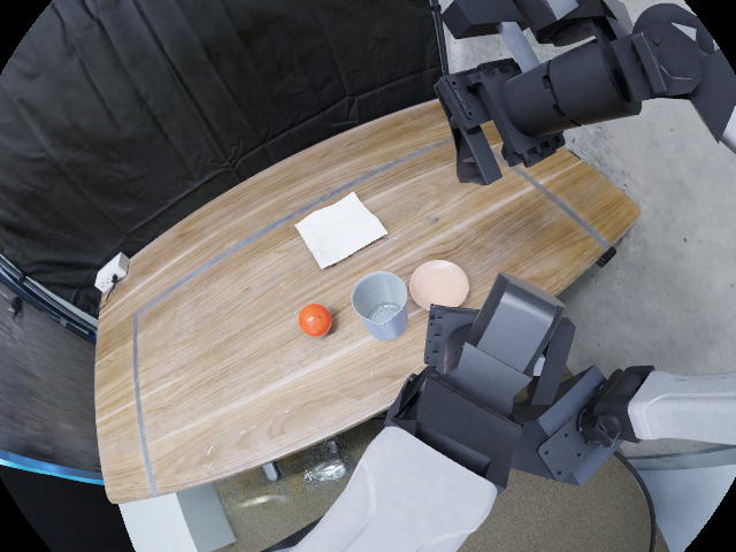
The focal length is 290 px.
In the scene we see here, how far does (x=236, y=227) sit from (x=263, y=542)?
1.403m

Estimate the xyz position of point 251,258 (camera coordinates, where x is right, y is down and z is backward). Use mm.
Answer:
(-259, -40, -606)

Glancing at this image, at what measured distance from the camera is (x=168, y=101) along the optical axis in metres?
0.494

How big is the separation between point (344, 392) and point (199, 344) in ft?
1.067

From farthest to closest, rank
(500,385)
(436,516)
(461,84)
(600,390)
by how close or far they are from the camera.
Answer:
(600,390) > (461,84) > (500,385) > (436,516)

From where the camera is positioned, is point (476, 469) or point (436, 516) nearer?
point (436, 516)

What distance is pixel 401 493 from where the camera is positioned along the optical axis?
0.291ft

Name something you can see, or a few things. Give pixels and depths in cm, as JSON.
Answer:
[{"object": "orange-red ball", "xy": [309, 317], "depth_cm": 43.7}, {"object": "pink dish", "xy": [443, 290], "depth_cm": 47.5}, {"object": "white power strip box", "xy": [102, 280], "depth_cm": 65.3}, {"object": "white napkin", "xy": [330, 227], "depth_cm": 60.3}, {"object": "translucent blue measuring cup", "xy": [390, 292], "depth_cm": 44.8}]

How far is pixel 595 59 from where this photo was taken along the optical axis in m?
0.098

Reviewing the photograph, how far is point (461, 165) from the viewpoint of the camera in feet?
0.906

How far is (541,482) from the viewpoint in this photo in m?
0.850

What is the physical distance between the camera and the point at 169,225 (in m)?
0.753

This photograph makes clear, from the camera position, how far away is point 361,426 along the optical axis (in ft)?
3.795

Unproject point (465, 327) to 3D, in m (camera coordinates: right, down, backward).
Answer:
(0.097, 0.051, -0.275)

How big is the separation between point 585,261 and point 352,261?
1.511ft

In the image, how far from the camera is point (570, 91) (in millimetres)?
128

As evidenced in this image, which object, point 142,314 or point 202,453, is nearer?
point 202,453

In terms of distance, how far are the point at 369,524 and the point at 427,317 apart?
1.300 ft
